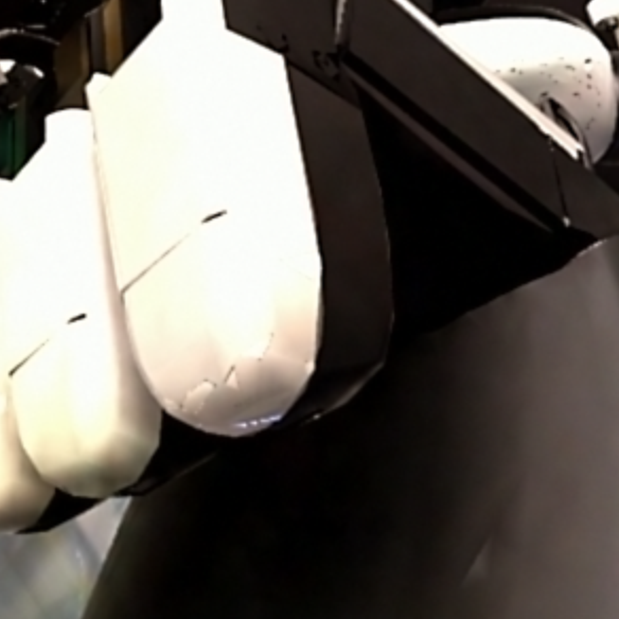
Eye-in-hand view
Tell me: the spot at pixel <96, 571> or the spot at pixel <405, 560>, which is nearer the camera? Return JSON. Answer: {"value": "spot at pixel <405, 560>"}
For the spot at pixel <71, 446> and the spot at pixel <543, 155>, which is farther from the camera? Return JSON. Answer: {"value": "spot at pixel <543, 155>"}
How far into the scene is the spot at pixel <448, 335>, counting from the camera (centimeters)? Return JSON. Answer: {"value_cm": 8.8}
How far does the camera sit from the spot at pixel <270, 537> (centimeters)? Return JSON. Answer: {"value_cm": 9.3}
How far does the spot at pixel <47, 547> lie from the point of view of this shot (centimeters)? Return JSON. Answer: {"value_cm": 33.1}
